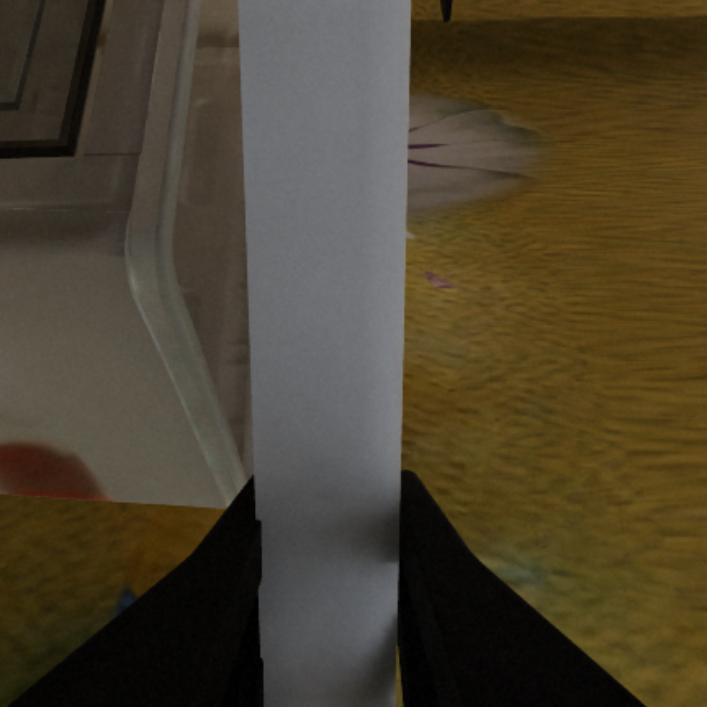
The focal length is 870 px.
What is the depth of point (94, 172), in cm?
31.4
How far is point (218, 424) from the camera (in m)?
0.409
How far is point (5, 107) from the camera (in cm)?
33.9
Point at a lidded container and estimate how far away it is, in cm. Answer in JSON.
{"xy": [316, 362], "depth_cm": 11.8}
